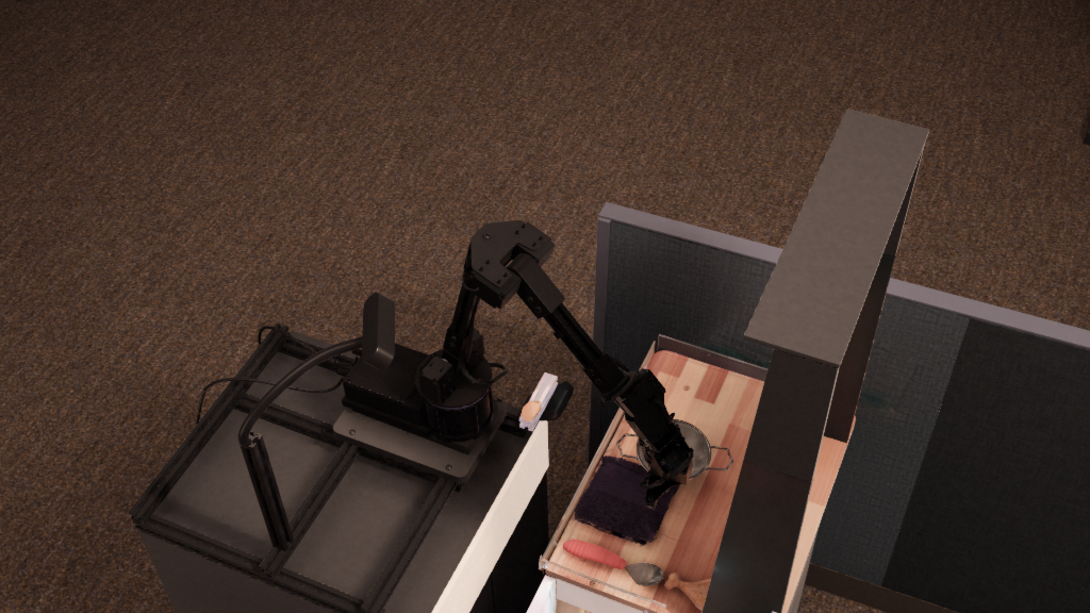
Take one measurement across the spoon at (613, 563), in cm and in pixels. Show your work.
True span ≈ 12.9 cm
Endpoints: (563, 546), (661, 579)
Span in the image = √((661 - 563)² + (579 - 546)²) = 103 px
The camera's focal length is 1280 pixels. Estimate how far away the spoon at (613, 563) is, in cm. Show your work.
Depth = focal length · true span / span in the image = 1280 · 12.9 / 103 = 160.3 cm
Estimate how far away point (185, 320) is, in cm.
258.1
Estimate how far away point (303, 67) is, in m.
3.146
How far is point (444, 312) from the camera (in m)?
2.583
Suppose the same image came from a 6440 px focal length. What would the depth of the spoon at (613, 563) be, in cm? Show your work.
Depth = focal length · true span / span in the image = 6440 · 12.9 / 103 = 806.6 cm
